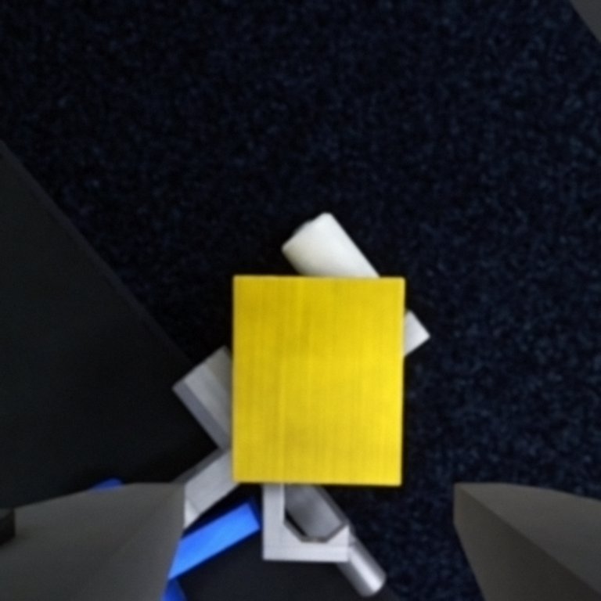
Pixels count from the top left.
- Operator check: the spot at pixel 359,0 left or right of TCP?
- right
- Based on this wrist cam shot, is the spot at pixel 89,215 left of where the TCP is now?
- yes
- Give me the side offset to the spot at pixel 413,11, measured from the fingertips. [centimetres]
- 2.5 cm to the right
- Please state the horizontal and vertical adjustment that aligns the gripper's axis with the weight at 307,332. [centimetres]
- 0.2 cm to the left; 2.9 cm up
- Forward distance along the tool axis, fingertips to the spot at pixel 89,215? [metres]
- about 0.058 m
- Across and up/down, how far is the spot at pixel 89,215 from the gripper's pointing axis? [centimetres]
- 5.9 cm to the left; 5.7 cm up
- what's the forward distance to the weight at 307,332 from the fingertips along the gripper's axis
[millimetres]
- about 19 mm
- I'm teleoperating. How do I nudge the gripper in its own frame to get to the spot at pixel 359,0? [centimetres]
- 1.1 cm to the right; 10.9 cm up; 5.0 cm forward
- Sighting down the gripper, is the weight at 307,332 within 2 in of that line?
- yes
